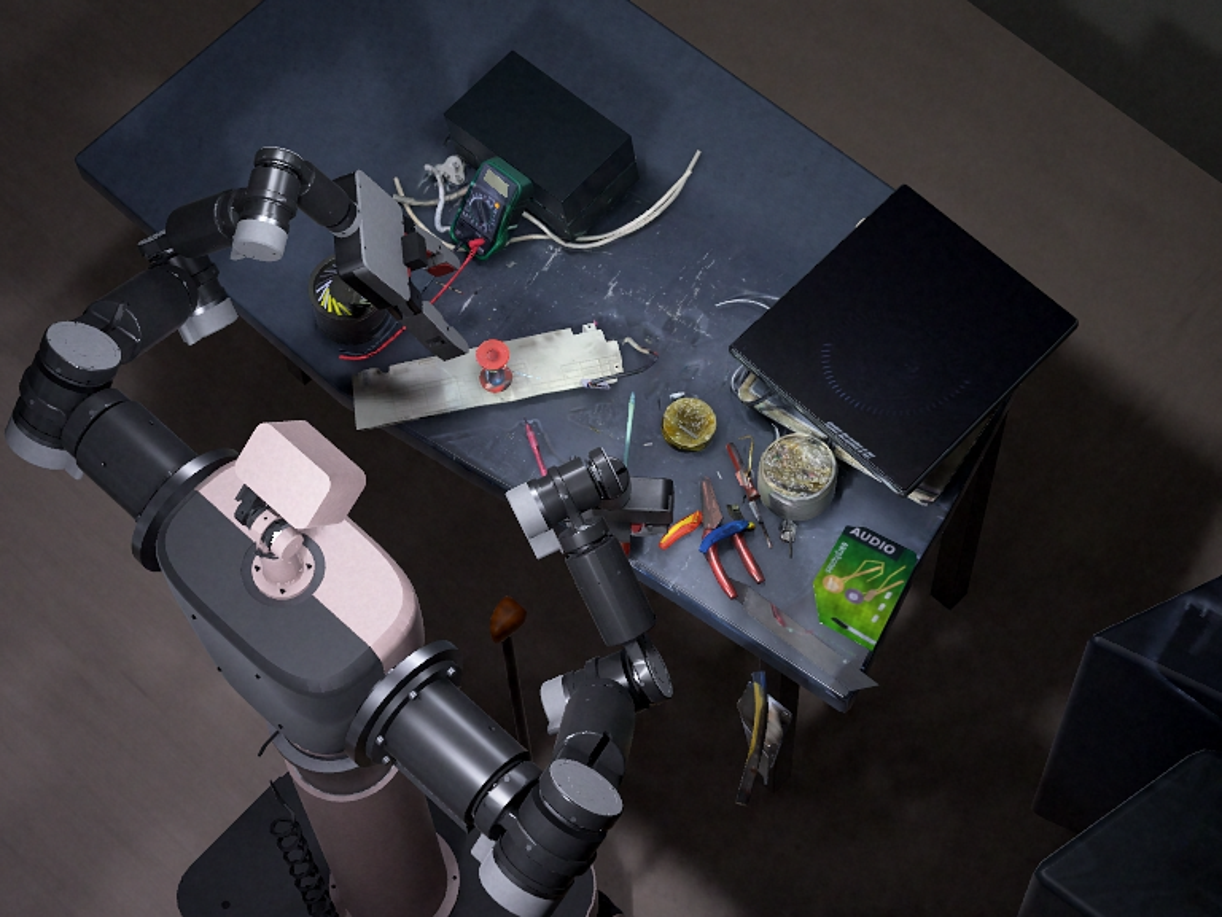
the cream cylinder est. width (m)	0.1
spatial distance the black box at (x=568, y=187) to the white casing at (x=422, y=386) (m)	0.3
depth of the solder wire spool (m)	3.5
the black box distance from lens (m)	3.5
